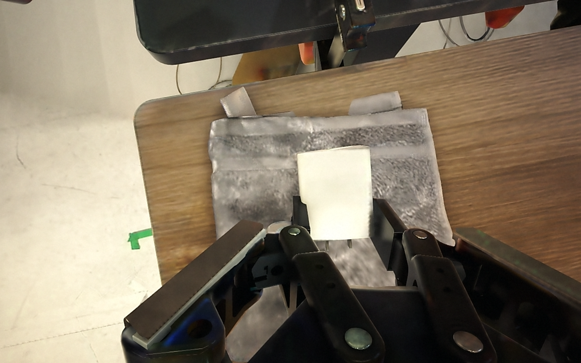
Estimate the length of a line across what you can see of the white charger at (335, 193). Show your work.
Real span ≈ 4.8 cm
Edges: (332, 148), (339, 239)
Apparent span = sqrt((339 - 332)^2 + (239 - 148)^2) = 91 px
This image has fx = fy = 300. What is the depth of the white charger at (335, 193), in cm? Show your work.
Distance from the camera = focal length * real span / apparent span = 300 * 4.8 / 91 = 15.8 cm
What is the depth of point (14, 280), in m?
0.895
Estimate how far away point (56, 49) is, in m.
0.946
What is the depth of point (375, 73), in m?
0.244
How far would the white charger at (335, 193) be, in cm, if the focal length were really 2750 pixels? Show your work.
Distance from the camera = focal length * real span / apparent span = 2750 * 4.8 / 91 = 145.1 cm
